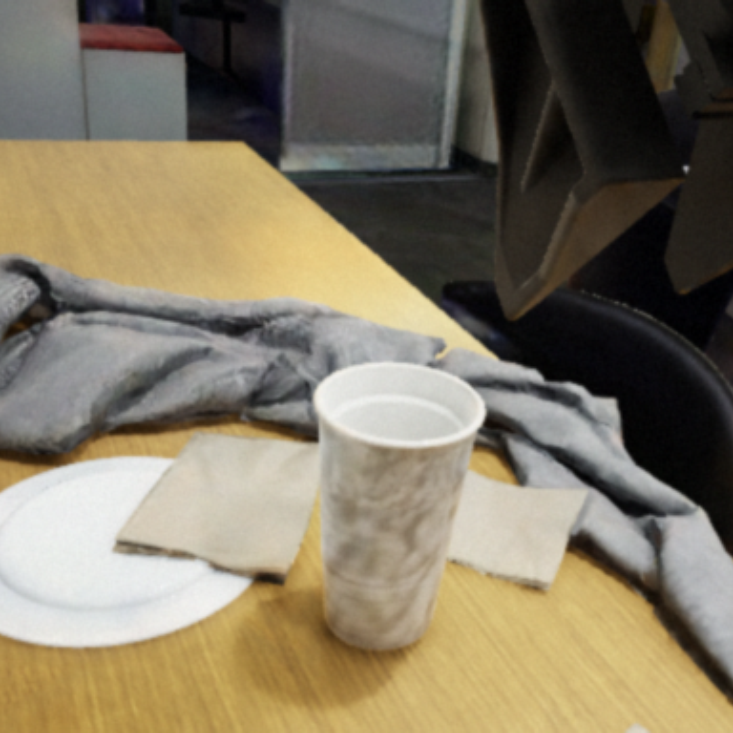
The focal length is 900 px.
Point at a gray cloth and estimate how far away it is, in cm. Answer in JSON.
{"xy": [245, 356], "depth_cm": 74.5}
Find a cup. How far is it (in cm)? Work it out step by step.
Pixel: (373, 424)
Edge pixels: (398, 362), (398, 648)
Span in the image = 648 - 362 = 286 px
Physical span: about 16.2 cm
Depth = focal length * physical span / span in the image = 900 * 16.2 / 286 = 51.0 cm
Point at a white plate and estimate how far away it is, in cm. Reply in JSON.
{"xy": [79, 506], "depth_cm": 57.6}
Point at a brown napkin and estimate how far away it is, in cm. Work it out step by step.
Pixel: (270, 508)
Edge pixels: (153, 485), (310, 516)
Span in the image = sqrt((310 - 153)^2 + (516 - 485)^2) = 160 px
Physical span: about 10.6 cm
Depth = focal length * physical span / span in the image = 900 * 10.6 / 160 = 59.6 cm
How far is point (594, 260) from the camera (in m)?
1.62
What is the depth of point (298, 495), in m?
0.63
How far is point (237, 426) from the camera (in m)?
0.71
